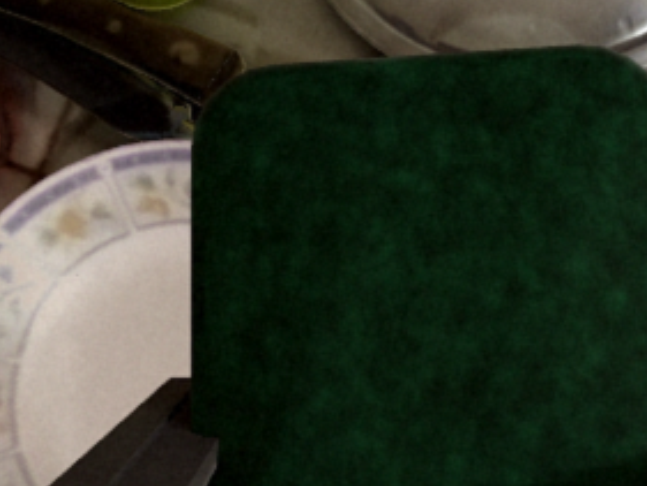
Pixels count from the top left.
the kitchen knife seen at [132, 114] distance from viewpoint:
230 mm
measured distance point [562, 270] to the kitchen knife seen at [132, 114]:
212 mm
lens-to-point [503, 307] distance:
56 mm
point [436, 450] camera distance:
54 mm
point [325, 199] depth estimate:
64 mm
